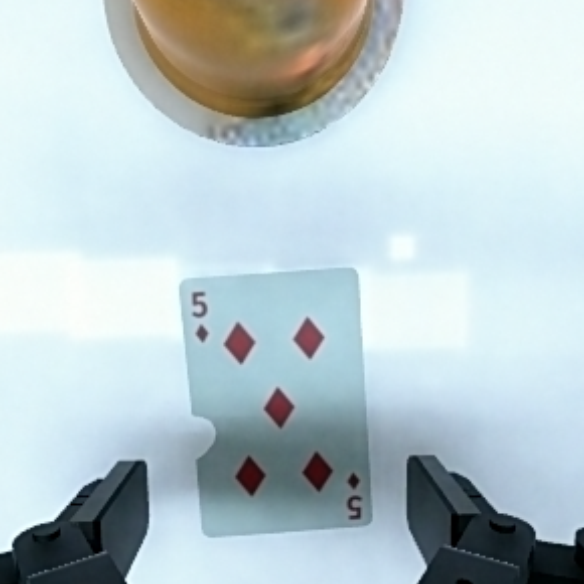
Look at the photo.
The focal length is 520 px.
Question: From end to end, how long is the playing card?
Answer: 85 millimetres.

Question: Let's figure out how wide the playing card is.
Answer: 56 millimetres.

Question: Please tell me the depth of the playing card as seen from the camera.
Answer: 168 millimetres.

